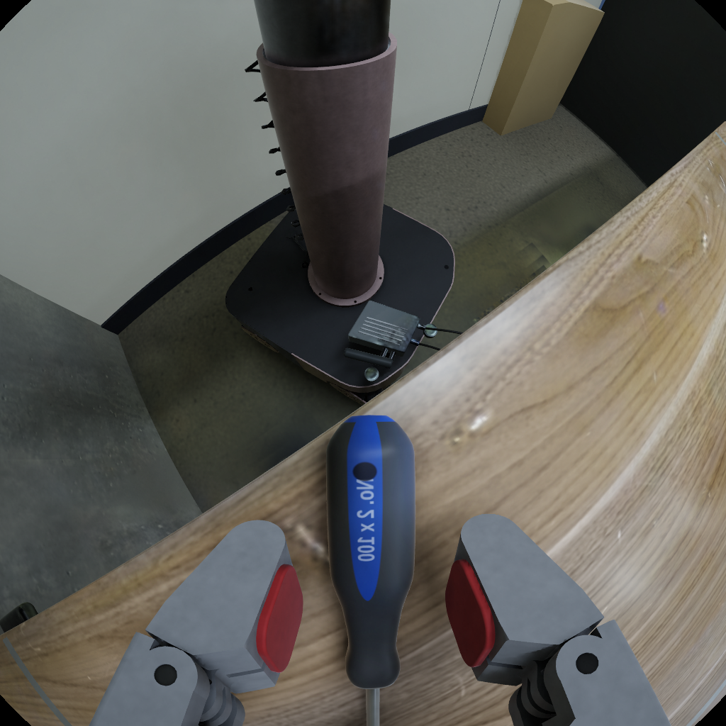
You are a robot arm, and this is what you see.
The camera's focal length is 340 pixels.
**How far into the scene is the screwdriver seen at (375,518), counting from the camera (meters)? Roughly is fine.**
The depth is 0.10m.

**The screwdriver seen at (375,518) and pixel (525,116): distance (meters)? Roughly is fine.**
Roughly 1.85m in a straight line.

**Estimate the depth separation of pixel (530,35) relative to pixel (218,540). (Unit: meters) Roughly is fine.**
Roughly 0.61m.

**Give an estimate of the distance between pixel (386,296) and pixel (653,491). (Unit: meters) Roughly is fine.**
Just about 0.74m.

